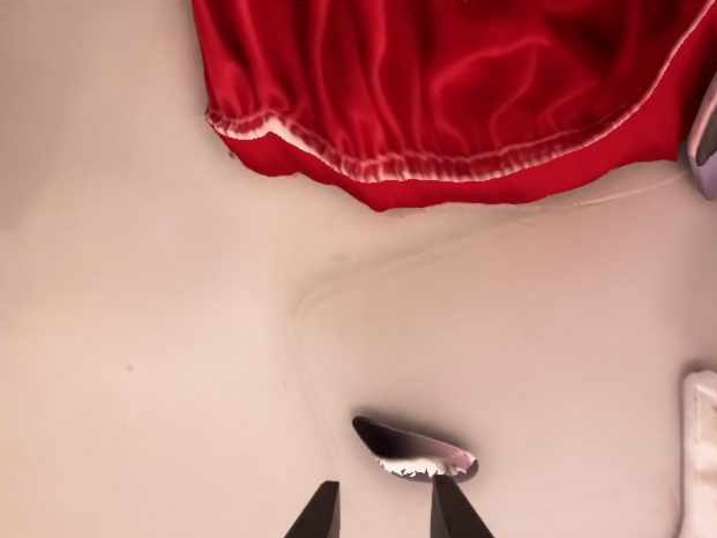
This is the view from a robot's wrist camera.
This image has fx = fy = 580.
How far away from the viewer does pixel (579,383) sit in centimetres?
It's roughly 20.0 cm from the lens.

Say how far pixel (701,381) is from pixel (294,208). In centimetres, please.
14.8 cm

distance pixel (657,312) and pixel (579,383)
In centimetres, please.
About 3.6 cm apart.

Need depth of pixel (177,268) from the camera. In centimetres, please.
Roughly 20.4 cm from the viewpoint.

